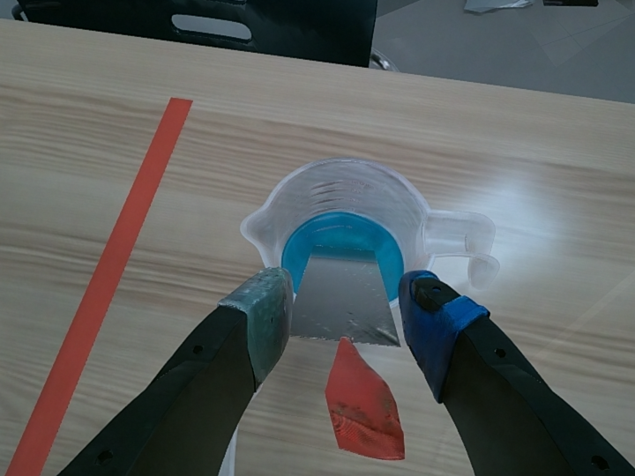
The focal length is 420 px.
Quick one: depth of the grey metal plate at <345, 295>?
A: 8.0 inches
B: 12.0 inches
A
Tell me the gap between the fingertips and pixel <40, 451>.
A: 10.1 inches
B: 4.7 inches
A
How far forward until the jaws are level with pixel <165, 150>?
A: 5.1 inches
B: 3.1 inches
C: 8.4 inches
C
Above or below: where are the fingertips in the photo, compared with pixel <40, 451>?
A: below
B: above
B
